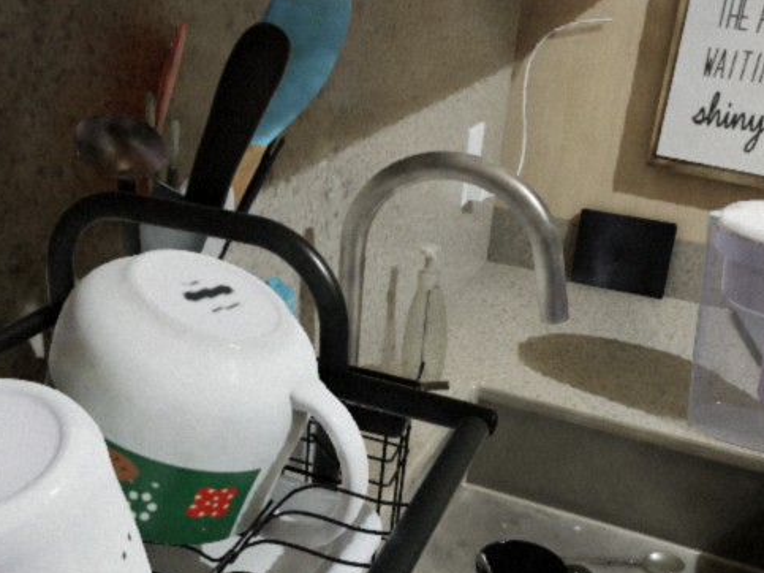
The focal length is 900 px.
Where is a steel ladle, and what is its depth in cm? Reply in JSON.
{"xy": [127, 146], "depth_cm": 45.9}
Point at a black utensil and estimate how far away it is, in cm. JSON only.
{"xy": [249, 78], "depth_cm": 39.4}
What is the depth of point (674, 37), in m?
1.27
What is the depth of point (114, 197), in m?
0.45
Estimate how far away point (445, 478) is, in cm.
36.3
